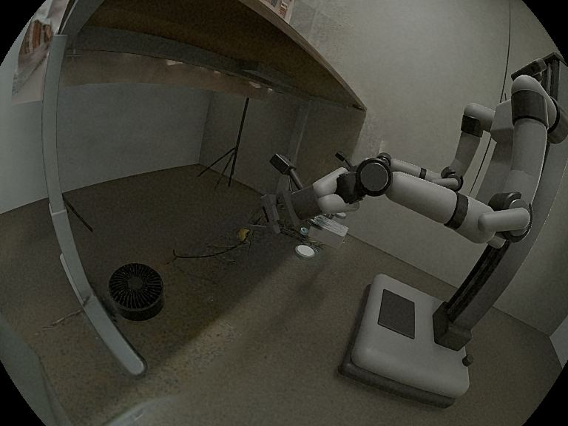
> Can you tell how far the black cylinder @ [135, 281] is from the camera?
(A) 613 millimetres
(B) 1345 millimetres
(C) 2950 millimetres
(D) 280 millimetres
A
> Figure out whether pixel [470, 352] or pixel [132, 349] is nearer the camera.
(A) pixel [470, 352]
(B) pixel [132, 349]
B
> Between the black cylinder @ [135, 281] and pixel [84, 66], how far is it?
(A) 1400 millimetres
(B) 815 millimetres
B
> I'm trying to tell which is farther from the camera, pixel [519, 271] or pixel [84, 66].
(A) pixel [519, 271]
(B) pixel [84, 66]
A
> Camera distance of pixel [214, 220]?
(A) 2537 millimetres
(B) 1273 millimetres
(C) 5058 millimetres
B
